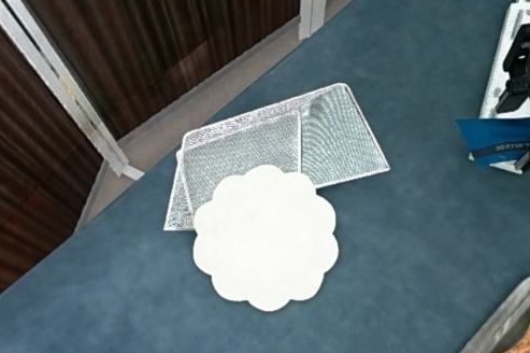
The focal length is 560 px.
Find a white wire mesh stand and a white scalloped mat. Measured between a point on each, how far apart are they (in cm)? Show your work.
White wire mesh stand: pixel (252, 125), depth ≈ 72.1 cm
White scalloped mat: pixel (283, 220), depth ≈ 67.6 cm
Difference in the image plane ≈ 12.4 cm
Depth difference = 72.1 − 67.6 = 4.5 cm
Straight-line distance = √(difference in the image plane² + depth difference²) = √(12.4² + 4.5²) = 13.2 cm
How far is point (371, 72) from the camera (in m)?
0.724
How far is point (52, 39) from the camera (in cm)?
101.8
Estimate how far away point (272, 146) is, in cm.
71.0
